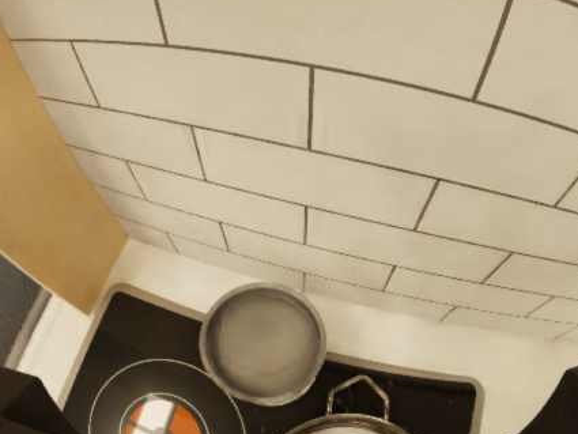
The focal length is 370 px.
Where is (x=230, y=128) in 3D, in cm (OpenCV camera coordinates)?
(-2.2, -3.3, 13.8)

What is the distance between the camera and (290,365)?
7.34 inches

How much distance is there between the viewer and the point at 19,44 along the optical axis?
0.129 metres

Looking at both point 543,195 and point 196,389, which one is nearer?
point 543,195

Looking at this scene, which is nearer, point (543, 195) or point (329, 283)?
point (543, 195)

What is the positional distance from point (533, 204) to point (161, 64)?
14.8 cm

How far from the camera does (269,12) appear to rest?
3.60 inches

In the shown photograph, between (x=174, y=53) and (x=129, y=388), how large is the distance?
0.697ft

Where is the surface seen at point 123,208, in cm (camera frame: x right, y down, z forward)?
(-11.4, -0.4, 24.0)

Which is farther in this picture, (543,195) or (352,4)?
(543,195)

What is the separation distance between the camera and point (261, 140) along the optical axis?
13.8 cm

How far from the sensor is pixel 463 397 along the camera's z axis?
0.209 metres

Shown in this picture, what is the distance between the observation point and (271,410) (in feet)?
0.701

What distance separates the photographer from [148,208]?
22.5 centimetres

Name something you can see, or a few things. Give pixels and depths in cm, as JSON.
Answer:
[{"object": "silver metal pot", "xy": [365, 419], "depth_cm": 18.1}]

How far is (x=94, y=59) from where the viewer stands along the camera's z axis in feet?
0.412

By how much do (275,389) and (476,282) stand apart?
12.0cm

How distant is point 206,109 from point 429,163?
0.083 metres
